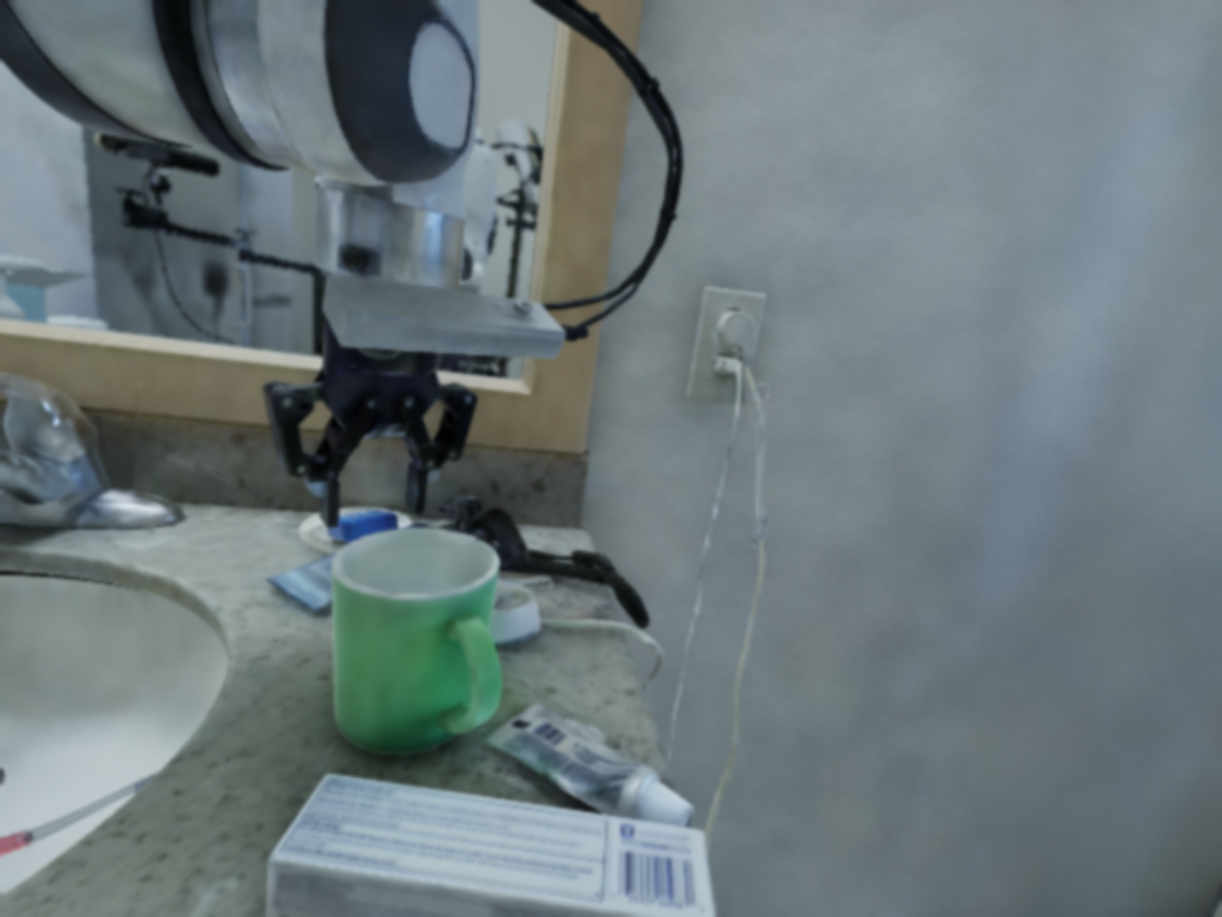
the toothbrush near (42,831) vs the green mug near (443,654) closest - the green mug
object width the green mug near (443,654) - 3 inches
3D dist the white cable near (724,365) to the small white tube near (531,740) - 15 inches
straight-line distance the green mug near (443,654) to the faucet handle near (29,428) - 15 inches
length (the green mug near (443,654)) - 4 inches
farther object (the white cable near (724,365) | the small white tube near (531,740)) - the white cable
